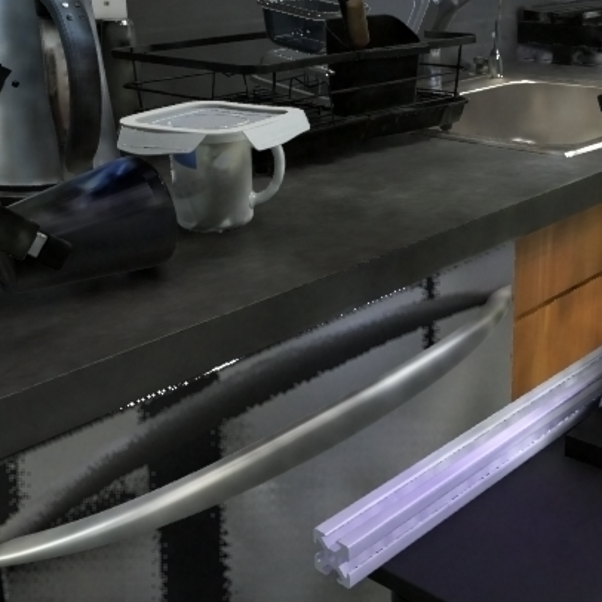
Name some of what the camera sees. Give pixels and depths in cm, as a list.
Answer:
- utensil handle (350, 20): 101.2 cm
- black wire dish rack (451, 42): 114.7 cm
- dark cup (138, 214): 69.3 cm

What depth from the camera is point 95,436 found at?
0.604 meters

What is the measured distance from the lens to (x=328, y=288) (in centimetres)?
72.7

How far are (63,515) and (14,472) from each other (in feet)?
0.168

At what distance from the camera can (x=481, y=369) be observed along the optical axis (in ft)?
3.033

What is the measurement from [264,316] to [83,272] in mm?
139

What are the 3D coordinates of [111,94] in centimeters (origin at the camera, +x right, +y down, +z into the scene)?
(-25.1, -27.5, 121.0)

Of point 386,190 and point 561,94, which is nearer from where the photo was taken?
point 386,190

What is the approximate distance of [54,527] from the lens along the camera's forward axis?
23.56 inches

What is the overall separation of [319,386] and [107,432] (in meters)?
0.200

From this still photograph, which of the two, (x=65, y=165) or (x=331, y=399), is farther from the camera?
(x=65, y=165)

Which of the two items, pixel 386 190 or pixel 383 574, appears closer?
pixel 383 574

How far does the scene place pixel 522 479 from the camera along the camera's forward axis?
56.6cm

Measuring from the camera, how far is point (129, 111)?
121.7 cm

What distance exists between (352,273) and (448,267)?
0.134 metres

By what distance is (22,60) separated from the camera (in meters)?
0.895

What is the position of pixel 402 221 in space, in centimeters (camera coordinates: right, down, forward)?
(9.5, -7.4, 85.0)

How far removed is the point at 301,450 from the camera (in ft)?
2.170
